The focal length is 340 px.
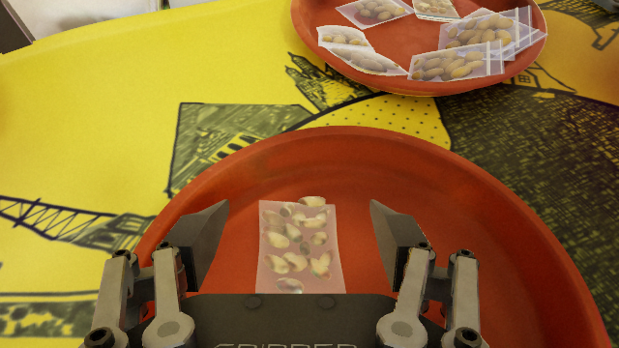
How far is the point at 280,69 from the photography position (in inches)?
13.22

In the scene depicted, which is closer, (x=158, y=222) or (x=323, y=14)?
(x=158, y=222)

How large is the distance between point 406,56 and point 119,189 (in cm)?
28.4

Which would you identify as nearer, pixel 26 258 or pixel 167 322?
pixel 167 322

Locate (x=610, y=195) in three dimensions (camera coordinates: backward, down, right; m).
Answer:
(-0.252, 0.016, 0.220)

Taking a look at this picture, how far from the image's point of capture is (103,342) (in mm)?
70

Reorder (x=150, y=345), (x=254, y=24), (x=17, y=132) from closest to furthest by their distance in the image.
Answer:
1. (x=150, y=345)
2. (x=17, y=132)
3. (x=254, y=24)

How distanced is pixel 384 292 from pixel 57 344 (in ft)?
0.618

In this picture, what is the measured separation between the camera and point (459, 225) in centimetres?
23.4

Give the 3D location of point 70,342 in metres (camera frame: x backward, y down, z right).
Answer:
(-0.194, 0.095, -0.135)

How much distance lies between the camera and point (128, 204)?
24.6cm

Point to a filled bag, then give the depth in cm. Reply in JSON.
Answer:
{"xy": [354, 58], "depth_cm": 28.2}

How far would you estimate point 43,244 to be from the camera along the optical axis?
0.229 m

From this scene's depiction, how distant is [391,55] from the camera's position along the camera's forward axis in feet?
1.129

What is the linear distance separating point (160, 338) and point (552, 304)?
0.205 metres

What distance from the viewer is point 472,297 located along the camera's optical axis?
0.284 ft

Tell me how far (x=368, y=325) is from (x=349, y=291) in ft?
0.414

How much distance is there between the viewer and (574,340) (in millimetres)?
174
